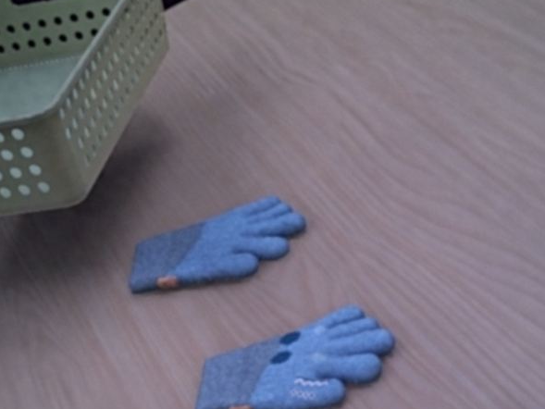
Input: In this picture, how far from the camera is the plain light blue glove located at (153, 266)?
(1) 165.9 centimetres
(2) 384.0 centimetres
(3) 252.4 centimetres
(4) 109.0 centimetres
Output: (4)
Input: the depth at pixel (226, 4)?
(1) 211.5 centimetres
(2) 146.1 centimetres
(3) 100.9 centimetres
Output: (2)
Input: How far from the camera would you say pixel (202, 18) is?
(1) 208.4 centimetres
(2) 145.3 centimetres
Output: (2)
Input: Measure how far pixel (202, 18) and the plain light blue glove located at (153, 266) are from each other.
(1) 120.3 centimetres
(2) 25.4 centimetres
(3) 71.7 centimetres
(4) 42.7 centimetres
Output: (4)
Input: Is distance camera to pixel (469, 84) smaller than 200 centimetres?
(1) No
(2) Yes
Output: (2)
Input: Give an estimate of the distance between pixel (226, 4) and pixel (469, 84).
(1) 52.8 centimetres
(2) 36.8 centimetres
(3) 75.7 centimetres
(4) 108.6 centimetres
Output: (2)
Input: Judging from the image, how far is pixel (128, 300) from pixel (84, 332)?
(1) 7.4 centimetres
(2) 13.8 centimetres
(3) 4.0 centimetres
Output: (3)
